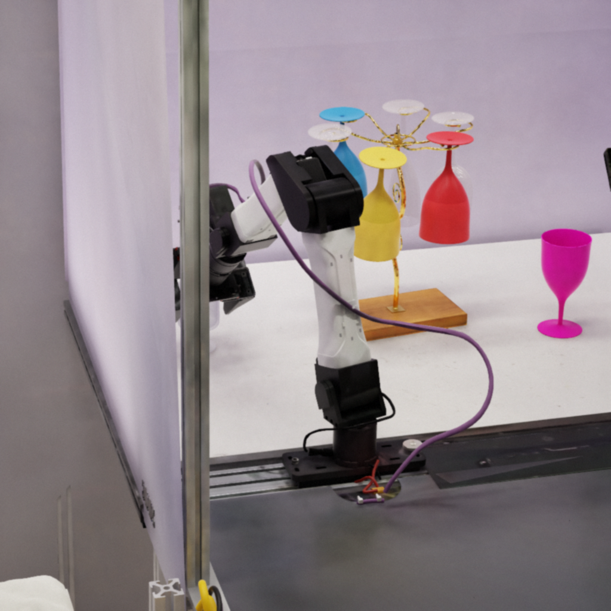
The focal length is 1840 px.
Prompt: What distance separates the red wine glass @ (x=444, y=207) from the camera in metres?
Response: Roughly 2.94 m.

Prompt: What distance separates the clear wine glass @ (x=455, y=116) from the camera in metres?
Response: Roughly 3.04 m.

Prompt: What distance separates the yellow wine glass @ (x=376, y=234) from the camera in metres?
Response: Roughly 2.92 m.

